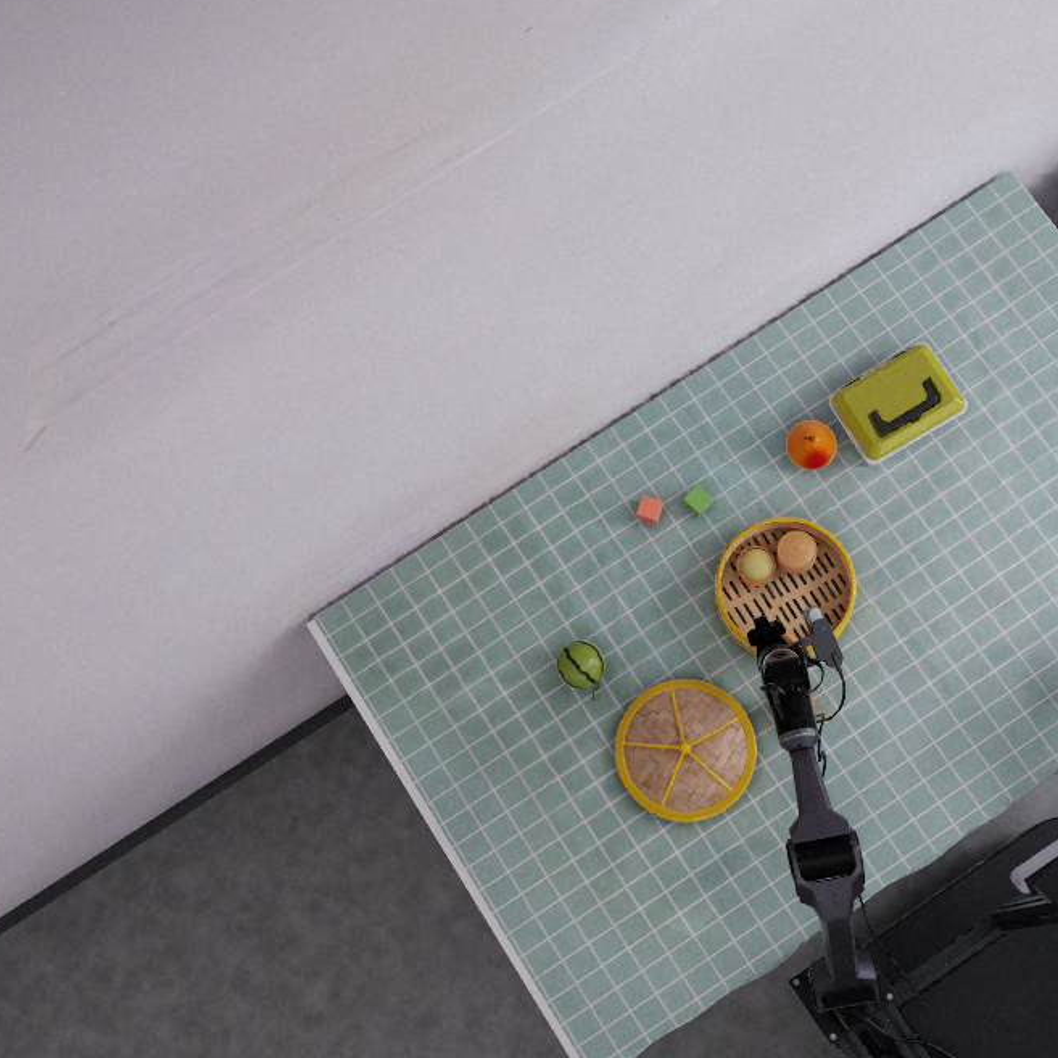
### Quick one: depth of the yellow rimmed steamer basket near (723, 601)? Tell me briefly.
The camera is 3.07 m from the yellow rimmed steamer basket near (723, 601).

### width of the green lidded storage box? Tell me briefly.
roughly 0.13 m

### Along its longest axis, how long is the green lidded storage box? Tell me briefly.
Looks like 0.19 m.

### From the camera, how far is the green lidded storage box? Tell me briefly.
I'd say 3.07 m.

